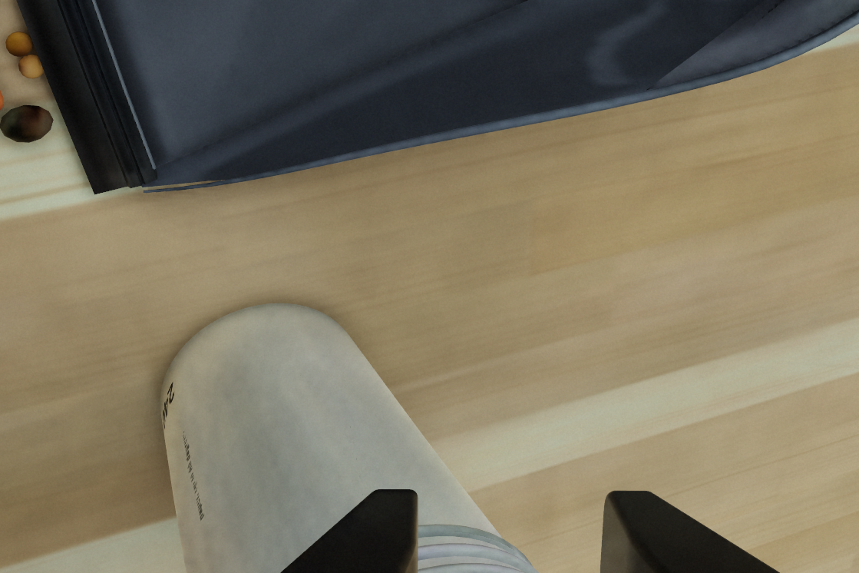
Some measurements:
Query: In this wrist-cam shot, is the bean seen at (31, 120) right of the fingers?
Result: No
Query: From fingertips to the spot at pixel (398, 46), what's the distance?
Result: ~18.4 cm
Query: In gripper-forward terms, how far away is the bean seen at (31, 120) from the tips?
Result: ~15.0 cm
